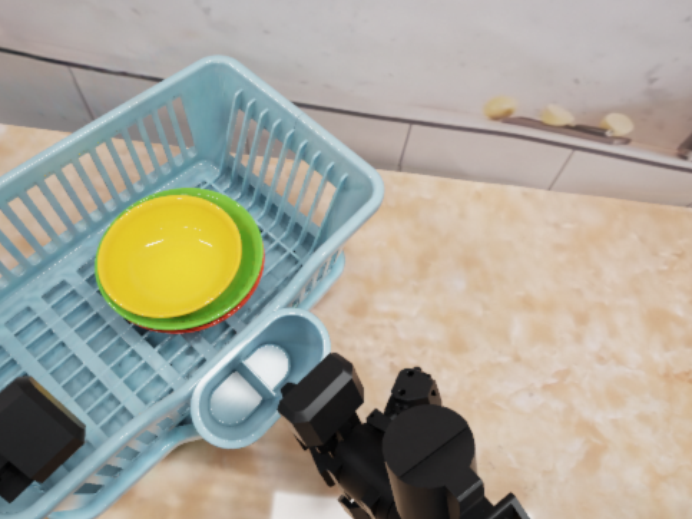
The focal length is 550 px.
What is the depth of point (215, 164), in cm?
72.3
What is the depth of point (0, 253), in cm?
68.6
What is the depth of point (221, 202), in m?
0.628
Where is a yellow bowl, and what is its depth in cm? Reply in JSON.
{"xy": [185, 238], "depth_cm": 63.2}
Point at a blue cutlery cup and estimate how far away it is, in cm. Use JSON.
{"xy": [258, 359], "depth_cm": 60.5}
